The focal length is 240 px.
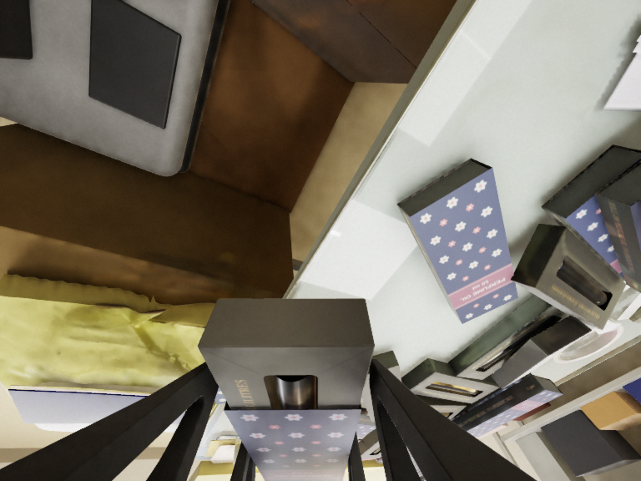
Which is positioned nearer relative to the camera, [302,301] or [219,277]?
[302,301]

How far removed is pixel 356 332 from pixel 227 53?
85.5 cm

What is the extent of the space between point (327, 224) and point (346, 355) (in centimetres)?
14.7

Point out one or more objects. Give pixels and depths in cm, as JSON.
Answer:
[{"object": "blue floral box", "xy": [481, 259], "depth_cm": 20.3}, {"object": "dark gray tray box", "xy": [238, 334], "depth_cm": 8.1}, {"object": "blue floral sleeve", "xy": [282, 453], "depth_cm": 14.1}]

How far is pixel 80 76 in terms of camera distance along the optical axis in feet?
1.662

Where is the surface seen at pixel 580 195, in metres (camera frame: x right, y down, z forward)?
(0.203, -0.035, 0.188)

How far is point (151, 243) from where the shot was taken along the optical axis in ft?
1.694

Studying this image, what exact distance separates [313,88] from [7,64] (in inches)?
26.53

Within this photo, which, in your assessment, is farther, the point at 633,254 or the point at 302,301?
the point at 633,254

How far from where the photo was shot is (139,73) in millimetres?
512

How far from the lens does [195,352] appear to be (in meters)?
0.424

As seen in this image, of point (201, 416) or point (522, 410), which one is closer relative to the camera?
point (201, 416)

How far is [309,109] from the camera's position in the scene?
78.0 cm

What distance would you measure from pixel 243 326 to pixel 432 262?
0.540ft

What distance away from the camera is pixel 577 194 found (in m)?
0.189

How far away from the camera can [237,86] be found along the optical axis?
71.8cm

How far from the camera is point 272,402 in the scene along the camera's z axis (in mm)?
114

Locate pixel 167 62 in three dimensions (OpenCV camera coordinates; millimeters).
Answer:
(-325, -378, 508)
